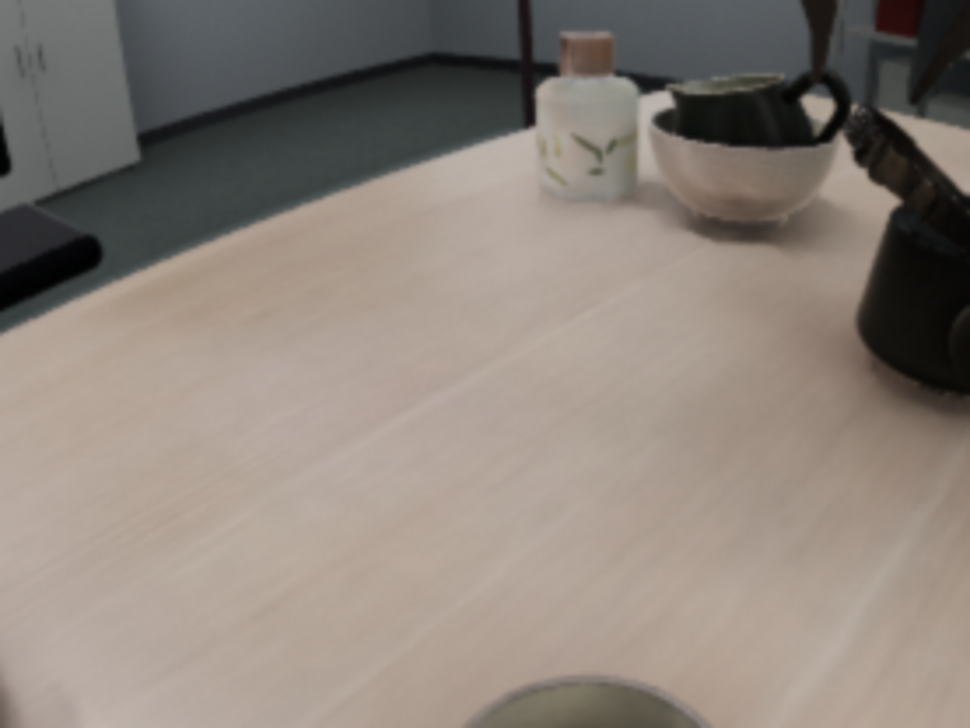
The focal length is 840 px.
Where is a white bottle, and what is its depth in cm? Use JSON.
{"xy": [600, 169], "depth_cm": 51.3}
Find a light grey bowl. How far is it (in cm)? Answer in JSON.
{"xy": [789, 180], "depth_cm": 44.2}
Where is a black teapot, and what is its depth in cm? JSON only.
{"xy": [922, 320], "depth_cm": 31.4}
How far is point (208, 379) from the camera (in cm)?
35.2
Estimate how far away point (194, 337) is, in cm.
38.6
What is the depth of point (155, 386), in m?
0.348
